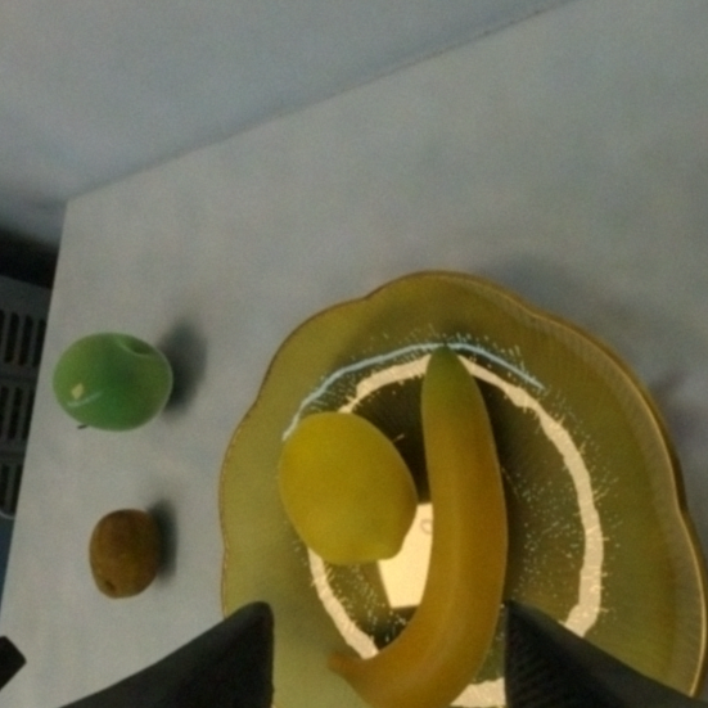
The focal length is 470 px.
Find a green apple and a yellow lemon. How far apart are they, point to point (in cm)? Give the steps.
Green apple: pixel (89, 391), depth ≈ 32.8 cm
Yellow lemon: pixel (333, 495), depth ≈ 20.8 cm
Difference across the image ≈ 19.2 cm
Depth difference = 32.8 - 20.8 = 12.0 cm
Total distance = √(difference across the image² + depth difference²) = √(19.2² + 12.0²) = 22.6 cm
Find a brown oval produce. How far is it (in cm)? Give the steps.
Location: (111, 545)
Opposite edges: (123, 509), (123, 598)
Size in the image = 598 - 509 = 89 px
Real size ≈ 6.5 cm
Distance = focal length · real size / size in the image = 470 · 6.5 / 89 = 34.3 cm
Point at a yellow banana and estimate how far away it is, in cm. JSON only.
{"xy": [474, 481], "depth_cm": 20.2}
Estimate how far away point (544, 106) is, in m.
0.241
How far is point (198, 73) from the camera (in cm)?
32.7
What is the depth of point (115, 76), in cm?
33.8
